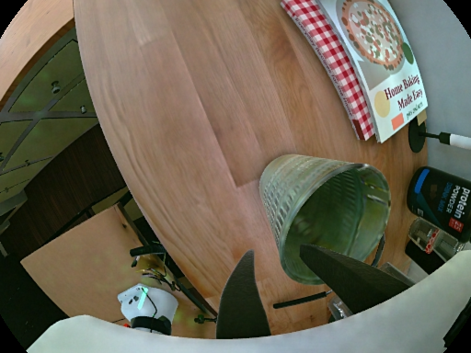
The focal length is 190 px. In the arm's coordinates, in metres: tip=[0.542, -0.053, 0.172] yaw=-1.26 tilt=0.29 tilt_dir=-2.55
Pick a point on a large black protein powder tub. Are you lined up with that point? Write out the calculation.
Large black protein powder tub: pixel (442, 190)
Going straight down, the gripper lands at: (248, 193)
Gap right in the image ≈ 0.402 m
Gap up in the image ≈ 0.000 m
Image right, in the arm's axes = (cos(yaw), sin(yaw)) = (cos(-1.26), sin(-1.26)) = (0.306, -0.952)
Image up, in the arm's axes = (-sin(yaw), cos(yaw)) = (0.952, 0.306)
Move = gap right × image right + gap up × image up = 0.402 × (0.306, -0.952) + 0.000 × (0.952, 0.306) = (0.123, -0.383) m
Target = tip + move = (0.542, -0.053) + (0.123, -0.383) = (0.665, -0.436) m
Length of the move = √(0.123² + (-0.383)²) = 0.402 m
Lined up (within 0.02 m)? 0.402 ≥ 0.02, so no
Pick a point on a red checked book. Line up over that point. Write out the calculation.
Red checked book: pixel (338, 68)
Going straight down, the gripper lands at: (248, 193)
Gap right in the image ≈ 0.134 m
Gap up in the image ≈ 0.189 m
Image right, in the arm's axes = (cos(yaw), sin(yaw)) = (cos(-1.26), sin(-1.26)) = (0.306, -0.952)
Image up, in the arm's axes = (-sin(yaw), cos(yaw)) = (0.952, 0.306)
Move = gap right × image right + gap up × image up = 0.134 × (0.306, -0.952) + 0.189 × (0.952, 0.306) = (0.221, -0.070) m
Target = tip + move = (0.542, -0.053) + (0.221, -0.070) = (0.763, -0.123) m
Length of the move = √(0.221² + (-0.070)²) = 0.232 m
Lined up to begin with (within 0.02 m)? 0.232 ≥ 0.02, so no
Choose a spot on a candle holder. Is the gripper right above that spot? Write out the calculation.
Candle holder: pixel (415, 132)
Going straight down, the gripper lands at: (248, 193)
Gap right in the image ≈ 0.396 m
Gap up in the image ≈ 0.108 m
Image right, in the arm's axes = (cos(yaw), sin(yaw)) = (cos(-1.26), sin(-1.26)) = (0.306, -0.952)
Image up, in the arm's axes = (-sin(yaw), cos(yaw)) = (0.952, 0.306)
Move = gap right × image right + gap up × image up = 0.396 × (0.306, -0.952) + 0.108 × (0.952, 0.306) = (0.224, -0.344) m
Target = tip + move = (0.542, -0.053) + (0.224, -0.344) = (0.766, -0.397) m
Length of the move = √(0.224² + (-0.344)²) = 0.411 m
Lined up (within 0.02 m)? 0.411 ≥ 0.02, so no
